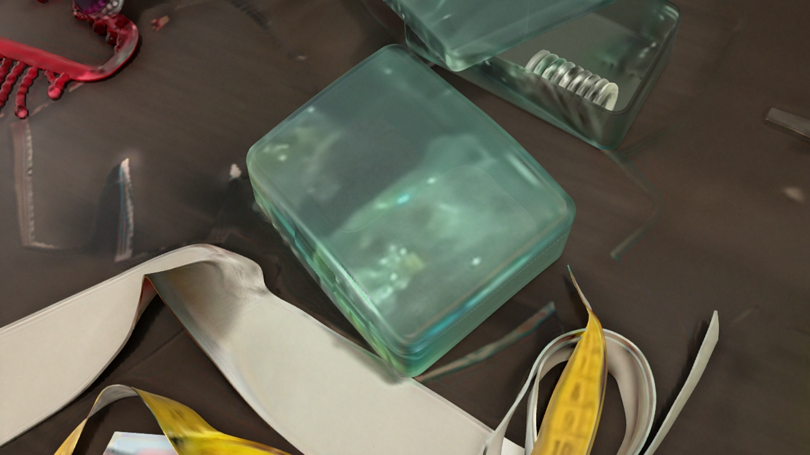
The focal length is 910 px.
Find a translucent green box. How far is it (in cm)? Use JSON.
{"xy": [448, 234], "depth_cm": 34.8}
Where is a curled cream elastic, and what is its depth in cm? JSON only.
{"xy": [623, 368], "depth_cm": 34.6}
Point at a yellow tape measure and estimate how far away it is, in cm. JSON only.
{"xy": [573, 405], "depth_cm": 32.5}
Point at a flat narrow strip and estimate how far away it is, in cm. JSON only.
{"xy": [786, 121], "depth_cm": 40.6}
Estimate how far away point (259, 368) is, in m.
0.357
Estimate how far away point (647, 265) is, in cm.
37.7
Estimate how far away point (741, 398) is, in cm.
34.7
